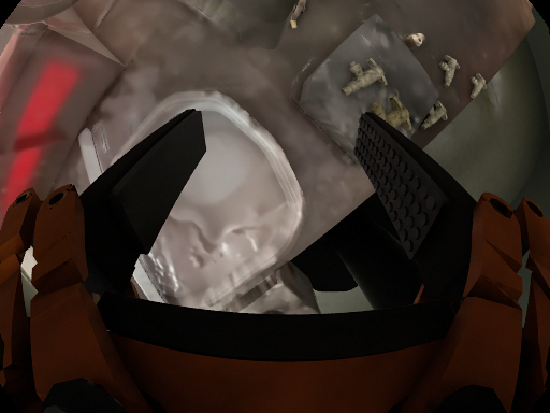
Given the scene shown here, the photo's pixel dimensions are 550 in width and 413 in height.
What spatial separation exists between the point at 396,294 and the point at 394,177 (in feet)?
1.29

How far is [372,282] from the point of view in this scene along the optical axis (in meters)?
0.43

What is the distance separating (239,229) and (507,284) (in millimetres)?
217

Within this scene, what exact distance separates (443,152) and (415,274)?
116.8cm

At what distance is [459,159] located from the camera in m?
1.13

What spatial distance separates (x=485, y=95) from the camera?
3.220 feet

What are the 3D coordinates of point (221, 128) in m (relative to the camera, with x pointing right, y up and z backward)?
(-0.049, 0.072, -0.196)

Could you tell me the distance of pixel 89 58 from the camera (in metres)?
0.13

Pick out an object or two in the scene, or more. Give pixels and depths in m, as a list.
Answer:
- yellowish fitting (399,117): 0.190 m
- valve fitting (447,68): 0.213 m
- flat white strip (86,148): 0.162 m

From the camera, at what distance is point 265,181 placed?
0.21 metres

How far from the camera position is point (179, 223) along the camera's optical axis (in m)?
0.21

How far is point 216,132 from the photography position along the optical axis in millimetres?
197

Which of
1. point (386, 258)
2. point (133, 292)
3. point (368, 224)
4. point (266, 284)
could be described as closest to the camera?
point (133, 292)

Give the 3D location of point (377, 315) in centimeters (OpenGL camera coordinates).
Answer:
(1.1, -1.2, -2.1)

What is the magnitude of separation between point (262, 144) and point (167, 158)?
0.14 metres

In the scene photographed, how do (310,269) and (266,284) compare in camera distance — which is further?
(310,269)

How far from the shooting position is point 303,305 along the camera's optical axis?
0.29 m

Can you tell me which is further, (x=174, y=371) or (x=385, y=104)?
(x=385, y=104)
